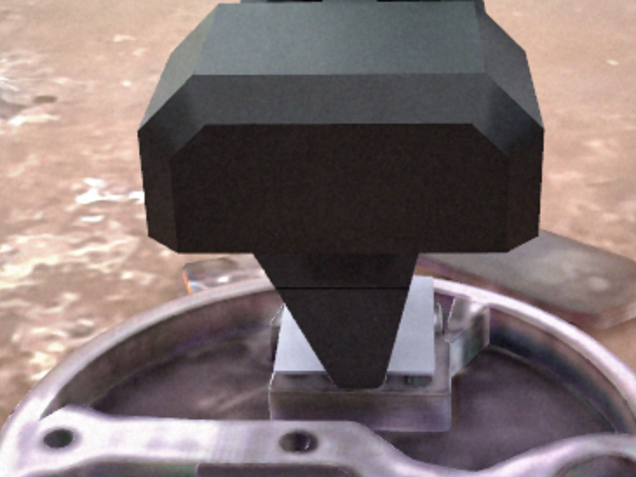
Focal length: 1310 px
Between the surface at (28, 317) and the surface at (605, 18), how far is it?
12.7 inches
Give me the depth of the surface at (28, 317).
14.8 inches
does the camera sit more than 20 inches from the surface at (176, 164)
no
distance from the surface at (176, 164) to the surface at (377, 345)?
4.0 inches
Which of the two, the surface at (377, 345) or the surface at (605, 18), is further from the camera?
the surface at (605, 18)
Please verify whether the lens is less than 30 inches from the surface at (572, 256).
yes
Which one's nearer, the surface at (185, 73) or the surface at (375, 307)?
the surface at (185, 73)
